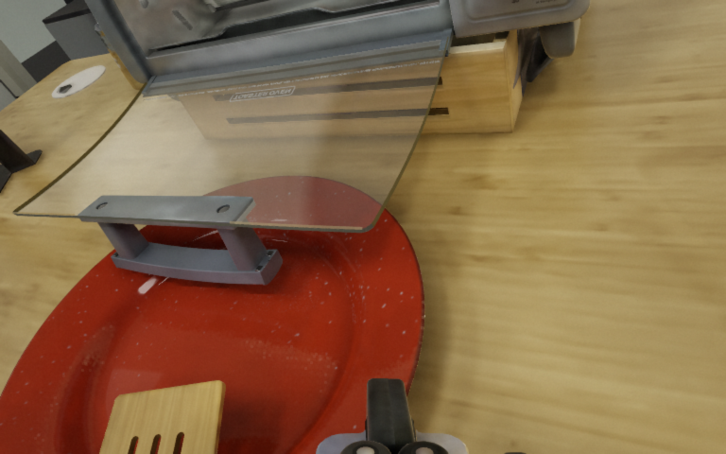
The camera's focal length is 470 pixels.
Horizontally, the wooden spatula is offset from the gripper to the left.
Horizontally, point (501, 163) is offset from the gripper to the right.
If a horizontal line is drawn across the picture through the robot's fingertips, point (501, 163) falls above it.
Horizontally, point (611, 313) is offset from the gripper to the right.
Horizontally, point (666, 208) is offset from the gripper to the right.
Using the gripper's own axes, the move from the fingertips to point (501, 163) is 3.4 inches right, 3.1 inches up and 7.1 inches forward.
